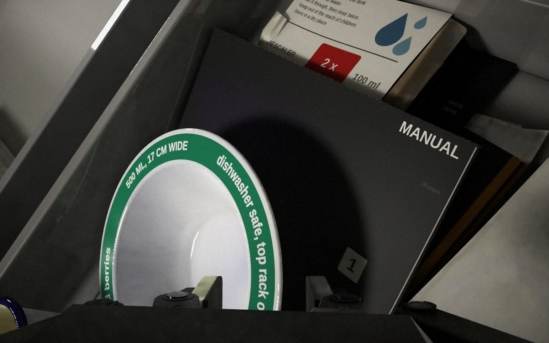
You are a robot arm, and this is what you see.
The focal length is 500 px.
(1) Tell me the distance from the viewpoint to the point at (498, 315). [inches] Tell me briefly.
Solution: About 9.0 in from the camera.
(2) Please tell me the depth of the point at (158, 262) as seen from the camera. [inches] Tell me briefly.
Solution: Estimated at 13.5 in.
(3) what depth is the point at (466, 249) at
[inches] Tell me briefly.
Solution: 9.7 in.
